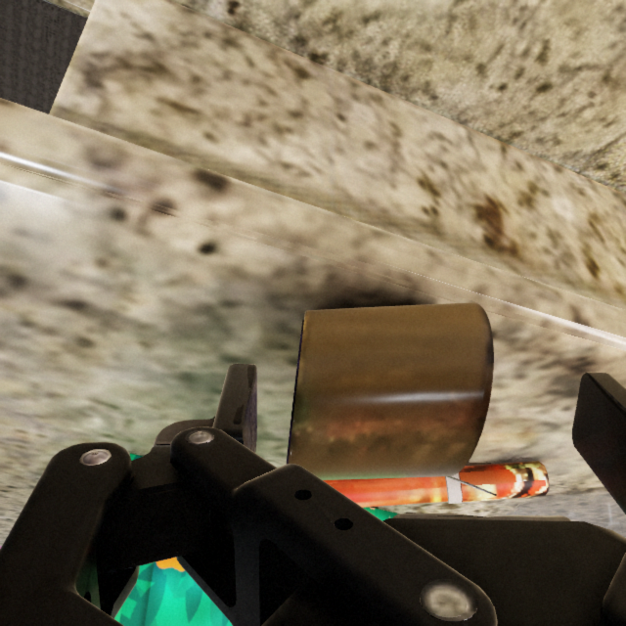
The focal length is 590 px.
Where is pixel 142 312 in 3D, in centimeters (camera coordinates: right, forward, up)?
(-5.8, 20.1, 0.0)

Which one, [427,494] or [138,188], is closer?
[138,188]

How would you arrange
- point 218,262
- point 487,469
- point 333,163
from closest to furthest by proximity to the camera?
1. point 218,262
2. point 333,163
3. point 487,469

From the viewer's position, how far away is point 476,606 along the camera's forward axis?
69mm

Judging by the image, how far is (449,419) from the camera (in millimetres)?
157

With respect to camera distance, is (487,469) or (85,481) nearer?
(85,481)

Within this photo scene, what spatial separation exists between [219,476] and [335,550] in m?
0.029

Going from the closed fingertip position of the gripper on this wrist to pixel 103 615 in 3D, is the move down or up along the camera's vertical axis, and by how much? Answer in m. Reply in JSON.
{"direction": "down", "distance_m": 0.016}

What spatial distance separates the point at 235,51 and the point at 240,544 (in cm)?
19.4

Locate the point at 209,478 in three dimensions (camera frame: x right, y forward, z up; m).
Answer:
(-0.018, 0.100, -0.028)

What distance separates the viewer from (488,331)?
16.0 cm

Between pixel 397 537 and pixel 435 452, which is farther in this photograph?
pixel 435 452

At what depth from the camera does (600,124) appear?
27.4 centimetres

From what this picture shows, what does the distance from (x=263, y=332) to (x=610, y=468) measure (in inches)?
4.63

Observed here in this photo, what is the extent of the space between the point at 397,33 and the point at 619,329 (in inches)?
5.71

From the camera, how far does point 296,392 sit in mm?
159

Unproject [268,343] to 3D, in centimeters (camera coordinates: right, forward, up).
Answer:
(-1.6, 21.8, -1.1)

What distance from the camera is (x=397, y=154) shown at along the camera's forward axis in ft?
0.789

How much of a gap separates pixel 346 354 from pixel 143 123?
10.0 centimetres

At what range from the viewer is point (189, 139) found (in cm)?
19.3

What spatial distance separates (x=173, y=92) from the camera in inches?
7.95

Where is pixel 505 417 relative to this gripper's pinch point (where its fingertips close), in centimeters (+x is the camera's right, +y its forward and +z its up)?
(6.1, 9.9, -2.7)

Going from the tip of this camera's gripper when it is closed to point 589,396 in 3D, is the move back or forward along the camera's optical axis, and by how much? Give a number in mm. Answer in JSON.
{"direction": "back", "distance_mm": 20}

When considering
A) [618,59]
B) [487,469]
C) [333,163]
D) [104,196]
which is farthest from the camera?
[487,469]

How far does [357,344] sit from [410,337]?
0.048 ft

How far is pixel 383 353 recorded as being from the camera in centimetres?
15.9

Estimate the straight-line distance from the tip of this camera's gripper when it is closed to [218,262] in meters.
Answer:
0.067
